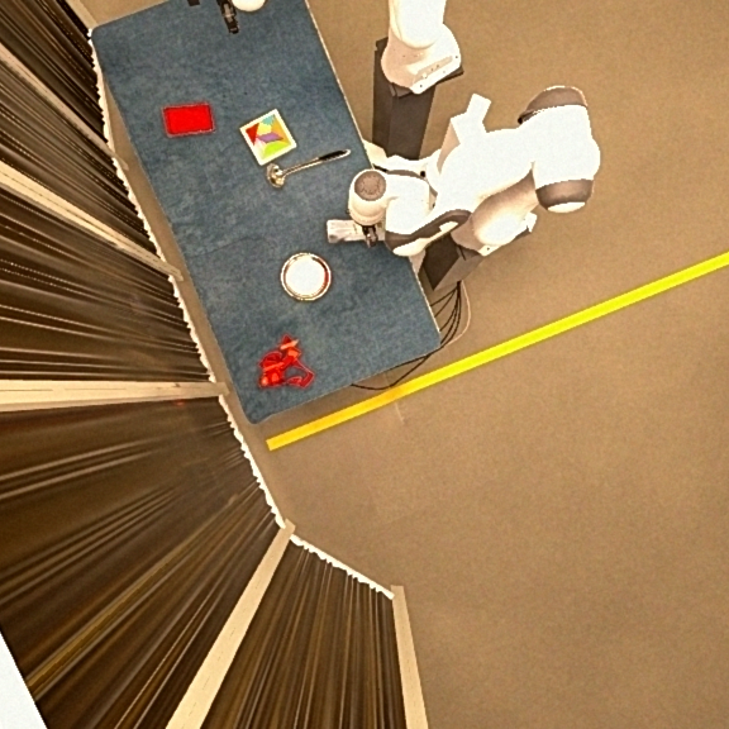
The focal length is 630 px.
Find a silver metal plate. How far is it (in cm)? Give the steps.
Location: (310, 268)
Edge pixels: (280, 276), (330, 276)
Apparent span = 330 - 280 = 50 px
Actual span: about 13.8 cm
Distance = focal length * actual span / apparent span = 630 * 13.8 / 50 = 173.9 cm
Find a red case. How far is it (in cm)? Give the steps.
Location: (198, 113)
Edge pixels: (163, 122), (212, 117)
Apparent span = sqrt((212 - 163)^2 + (122 - 117)^2) = 49 px
Actual span: about 13.7 cm
Distance = focal length * actual span / apparent span = 630 * 13.7 / 49 = 176.1 cm
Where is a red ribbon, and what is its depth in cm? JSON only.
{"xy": [272, 372], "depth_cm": 173.9}
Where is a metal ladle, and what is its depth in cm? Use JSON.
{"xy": [276, 179], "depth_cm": 178.7}
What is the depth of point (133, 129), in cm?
178.0
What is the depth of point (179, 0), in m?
1.794
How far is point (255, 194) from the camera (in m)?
1.792
